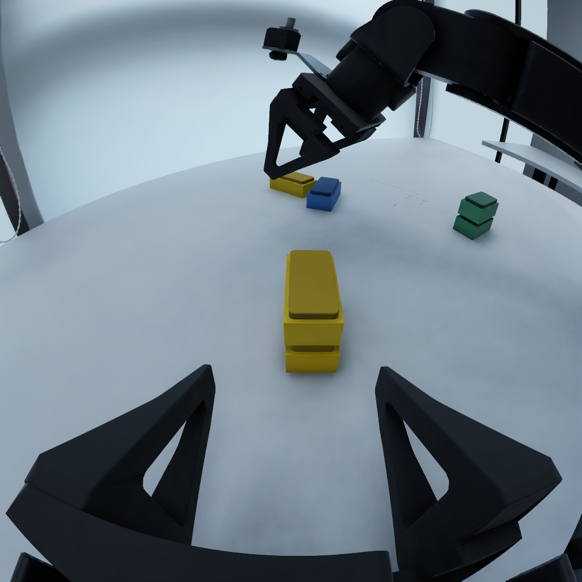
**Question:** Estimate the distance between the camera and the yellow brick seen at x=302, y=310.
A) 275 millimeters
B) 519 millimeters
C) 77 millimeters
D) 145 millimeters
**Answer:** D) 145 millimeters

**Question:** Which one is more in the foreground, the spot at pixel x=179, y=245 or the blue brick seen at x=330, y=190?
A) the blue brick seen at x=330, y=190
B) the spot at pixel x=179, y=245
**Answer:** B) the spot at pixel x=179, y=245

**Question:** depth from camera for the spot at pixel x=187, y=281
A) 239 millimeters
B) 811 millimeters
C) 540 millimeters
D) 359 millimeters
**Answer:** A) 239 millimeters

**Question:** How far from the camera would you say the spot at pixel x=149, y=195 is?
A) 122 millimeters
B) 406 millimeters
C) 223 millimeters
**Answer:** B) 406 millimeters

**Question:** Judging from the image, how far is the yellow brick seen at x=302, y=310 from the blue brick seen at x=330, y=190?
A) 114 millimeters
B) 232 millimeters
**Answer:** B) 232 millimeters

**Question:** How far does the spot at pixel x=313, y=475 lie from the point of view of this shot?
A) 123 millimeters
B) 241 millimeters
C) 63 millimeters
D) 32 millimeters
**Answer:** A) 123 millimeters

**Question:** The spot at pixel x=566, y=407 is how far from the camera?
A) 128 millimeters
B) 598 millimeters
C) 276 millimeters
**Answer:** A) 128 millimeters

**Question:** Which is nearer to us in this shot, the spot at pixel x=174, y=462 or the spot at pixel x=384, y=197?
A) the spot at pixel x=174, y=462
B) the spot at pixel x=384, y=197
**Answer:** A) the spot at pixel x=174, y=462

